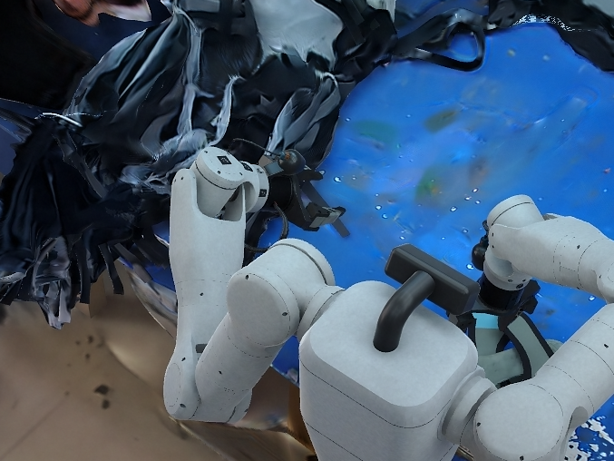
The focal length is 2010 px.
Input: Measure how far the spot at pixel <188, 154> and the black strips at pixel <538, 3> are from each other. Tell me briefly.
Output: Close to 0.77 meters.
Input: How far is the black strips at pixel <538, 3> from where the picture was taken? Answer in a sentence.
Output: I'd say 3.82 meters.
Input: Using depth, how far is the spot at pixel <587, 407> from the spot at pixel <277, 330>? Answer in a sentence.
Output: That's roughly 0.43 meters.
Input: How much distance separates the camera from the spot at pixel <542, 350>? Answer in a sentence.
Output: The spot at pixel <542, 350> sits about 3.26 meters away.
Input: How far is the spot at pixel <394, 298> to the spot at pixel <453, 350>? Tell me briefly.
Output: Looks like 0.11 meters.
Input: Give me the range from the camera to the spot at pixel <394, 298>. Tell me briefly.
Output: Close to 2.58 meters.
Input: Estimate, in the real 3D scene, the distance from the spot at pixel <327, 384> to the spot at pixel <542, 350>. Tell me briefly.
Output: Just about 0.73 meters.
Input: I'd like the distance from the camera to the spot at pixel <188, 154>. Tell me briefly.
Output: Close to 3.53 meters.
